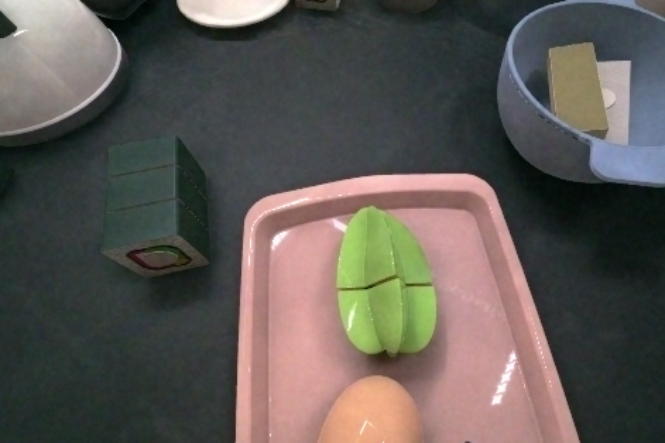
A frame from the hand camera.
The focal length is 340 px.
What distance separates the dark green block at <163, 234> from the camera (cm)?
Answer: Somewhere near 16.3 cm.
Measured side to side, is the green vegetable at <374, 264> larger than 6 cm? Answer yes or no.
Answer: No.
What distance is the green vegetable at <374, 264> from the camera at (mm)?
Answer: Approximately 154 mm.
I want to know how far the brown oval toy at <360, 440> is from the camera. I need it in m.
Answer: I'd say 0.120 m.
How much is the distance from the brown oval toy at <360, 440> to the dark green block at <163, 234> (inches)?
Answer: Best guess: 5.1 in.
